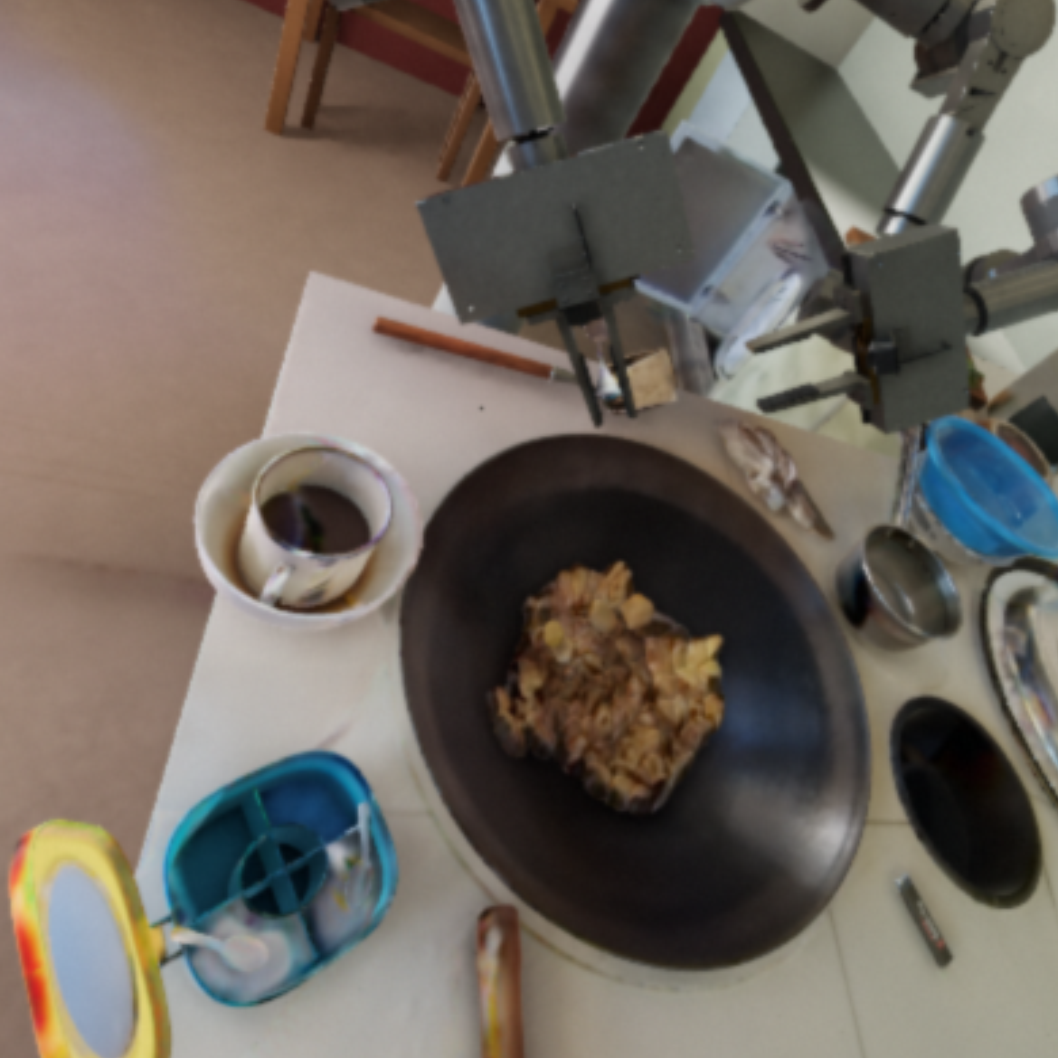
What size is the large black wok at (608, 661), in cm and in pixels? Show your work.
Real size ≈ 56.6 cm
Opposite edges: (477, 464), (793, 938)
Apparent size = √((793 − 477)² + (938 − 464)²) = 570 px
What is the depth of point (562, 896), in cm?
62.7
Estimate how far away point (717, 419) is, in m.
1.118
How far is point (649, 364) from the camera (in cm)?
102.2
